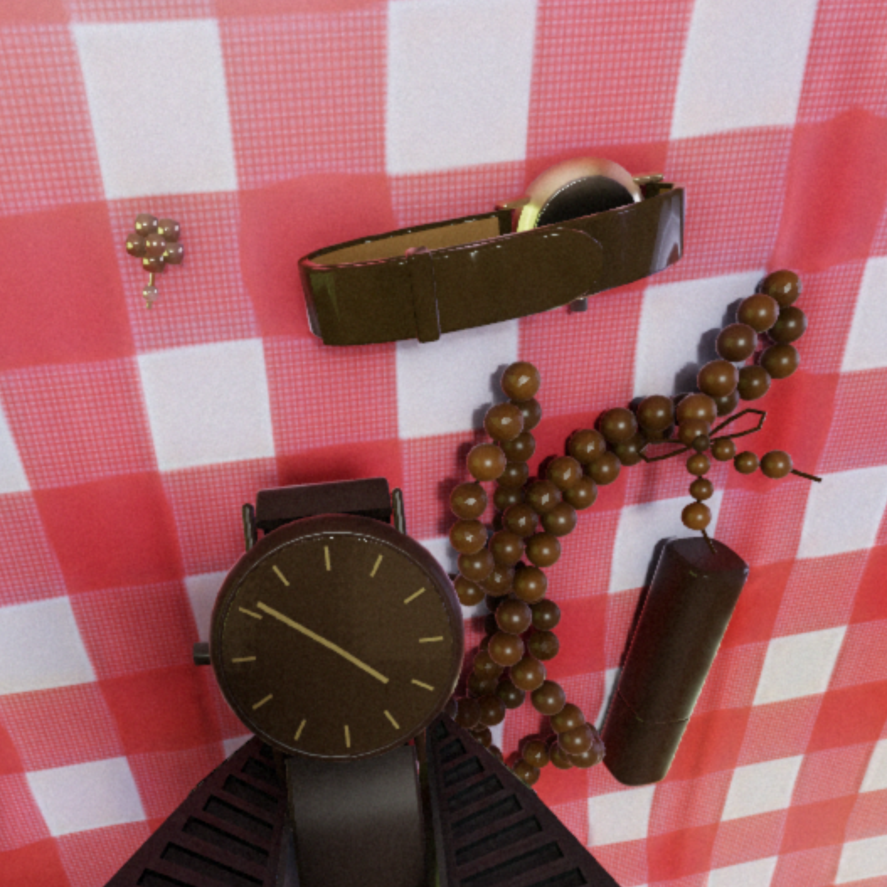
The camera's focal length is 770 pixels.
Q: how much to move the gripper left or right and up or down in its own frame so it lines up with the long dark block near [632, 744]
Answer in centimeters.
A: Go 7.3 centimeters to the right and 4.4 centimeters down.
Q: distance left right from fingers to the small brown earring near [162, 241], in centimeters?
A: I'd say 3.5 centimeters to the left.
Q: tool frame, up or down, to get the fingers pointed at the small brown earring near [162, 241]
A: Go up.
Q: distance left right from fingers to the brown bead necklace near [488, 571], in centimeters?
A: I'd say 2.7 centimeters to the right.
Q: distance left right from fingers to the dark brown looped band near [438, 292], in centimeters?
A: I'd say 1.3 centimeters to the right.
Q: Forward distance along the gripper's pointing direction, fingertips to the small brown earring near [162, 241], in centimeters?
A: Looks like 4.0 centimeters.
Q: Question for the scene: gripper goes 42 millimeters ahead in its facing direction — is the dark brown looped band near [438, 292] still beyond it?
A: no
